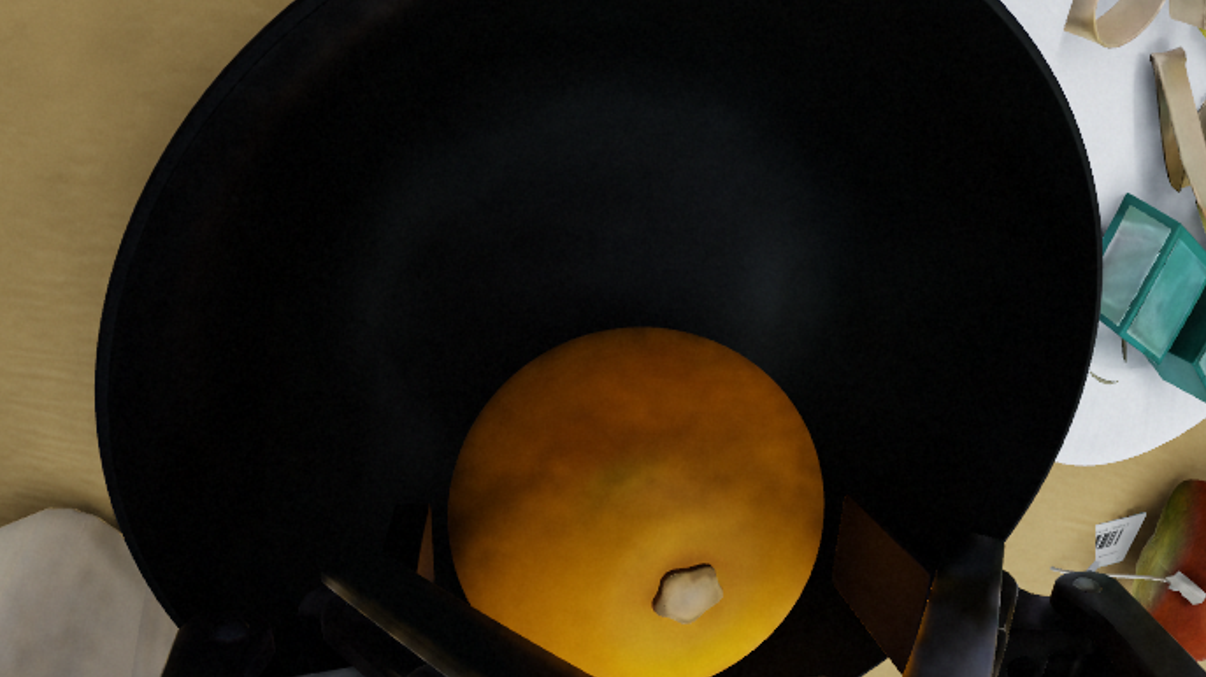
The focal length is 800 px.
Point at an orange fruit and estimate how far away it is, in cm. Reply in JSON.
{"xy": [566, 476], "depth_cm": 13.1}
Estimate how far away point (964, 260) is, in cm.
14.1
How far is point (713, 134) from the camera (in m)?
0.152
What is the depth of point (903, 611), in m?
0.128
